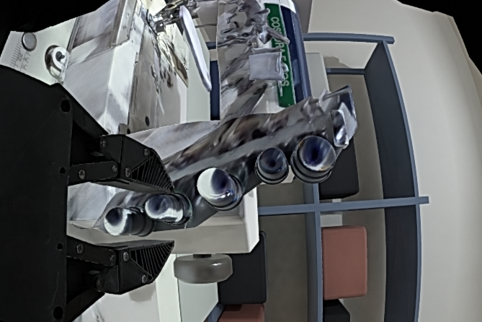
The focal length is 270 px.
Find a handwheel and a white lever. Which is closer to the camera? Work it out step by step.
Handwheel: at (185, 271), depth ≈ 34.9 cm
White lever: at (185, 17), depth ≈ 17.7 cm
Depths: 17.7 < 34.9
Closer: white lever
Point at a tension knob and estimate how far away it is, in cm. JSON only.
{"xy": [166, 212], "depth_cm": 17.8}
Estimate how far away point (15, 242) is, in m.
0.05
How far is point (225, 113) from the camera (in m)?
0.25
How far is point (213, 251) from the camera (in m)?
0.32
